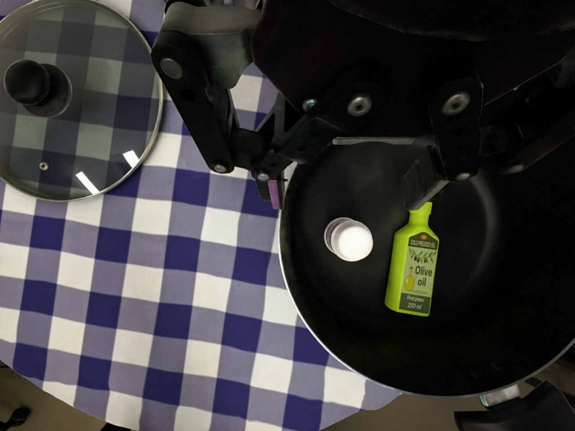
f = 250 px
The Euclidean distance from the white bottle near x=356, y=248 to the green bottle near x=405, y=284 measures 8.2 centimeters.
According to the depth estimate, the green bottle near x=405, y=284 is 26.1 centimeters from the camera.
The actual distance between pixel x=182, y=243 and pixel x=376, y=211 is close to 23.5 centimeters.
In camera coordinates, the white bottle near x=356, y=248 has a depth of 22.4 centimeters.
